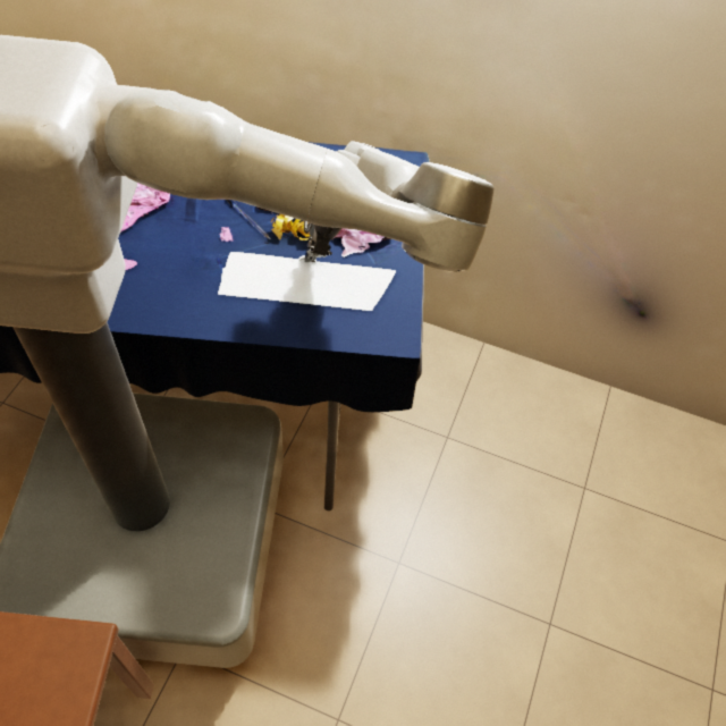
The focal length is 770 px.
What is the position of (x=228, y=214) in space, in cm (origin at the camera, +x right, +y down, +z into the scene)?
(-27.8, -30.6, 158.6)

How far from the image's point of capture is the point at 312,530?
6.583 ft

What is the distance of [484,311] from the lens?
2.283 meters

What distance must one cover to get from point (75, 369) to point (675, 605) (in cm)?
156.9

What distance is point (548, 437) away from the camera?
2.204 meters

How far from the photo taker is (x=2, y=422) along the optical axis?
213.9 cm

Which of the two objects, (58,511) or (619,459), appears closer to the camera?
(58,511)

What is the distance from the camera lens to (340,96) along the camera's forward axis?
1.916m

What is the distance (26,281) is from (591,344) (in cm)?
164.5

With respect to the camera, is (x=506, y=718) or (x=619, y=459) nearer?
(x=506, y=718)

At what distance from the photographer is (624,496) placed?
2.110 m

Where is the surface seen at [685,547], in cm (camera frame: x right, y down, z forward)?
(85.5, 48.8, 203.4)

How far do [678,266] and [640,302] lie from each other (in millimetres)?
160

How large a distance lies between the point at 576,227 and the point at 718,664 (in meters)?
1.125

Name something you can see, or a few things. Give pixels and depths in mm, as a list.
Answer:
- white paper [363,294]: 1477 mm

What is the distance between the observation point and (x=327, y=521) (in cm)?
202.3

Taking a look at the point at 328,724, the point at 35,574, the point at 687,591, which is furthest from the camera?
the point at 687,591

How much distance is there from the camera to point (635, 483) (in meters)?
2.133
